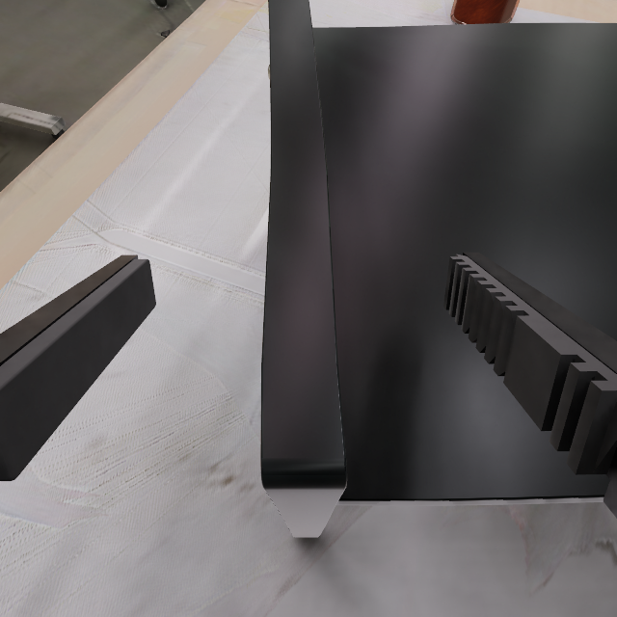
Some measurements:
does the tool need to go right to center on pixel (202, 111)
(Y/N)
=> N.
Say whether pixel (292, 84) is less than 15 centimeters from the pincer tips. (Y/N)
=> Y.
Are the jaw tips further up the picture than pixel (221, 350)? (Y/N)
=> Y.
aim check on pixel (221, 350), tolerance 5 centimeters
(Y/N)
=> N.
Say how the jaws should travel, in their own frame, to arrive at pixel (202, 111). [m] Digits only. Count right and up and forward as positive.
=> [-0.09, 0.05, 0.36]
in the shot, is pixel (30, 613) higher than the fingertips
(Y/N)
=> N.
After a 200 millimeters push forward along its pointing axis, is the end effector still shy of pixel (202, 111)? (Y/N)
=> Y.
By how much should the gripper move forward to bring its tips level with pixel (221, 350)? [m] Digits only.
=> 0.15
